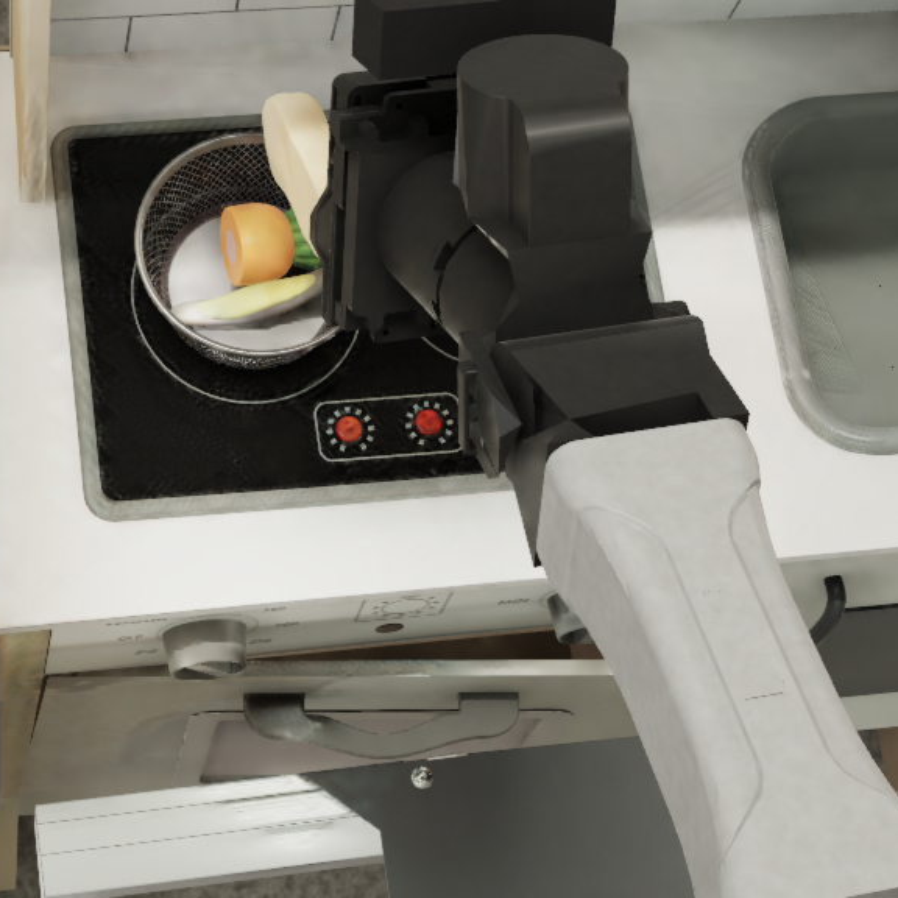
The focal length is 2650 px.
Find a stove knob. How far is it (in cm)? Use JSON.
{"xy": [201, 658], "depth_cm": 120.9}
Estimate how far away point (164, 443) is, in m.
1.191
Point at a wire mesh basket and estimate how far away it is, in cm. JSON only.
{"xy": [284, 334], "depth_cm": 121.3}
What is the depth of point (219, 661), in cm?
122.7
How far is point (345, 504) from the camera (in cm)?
119.7
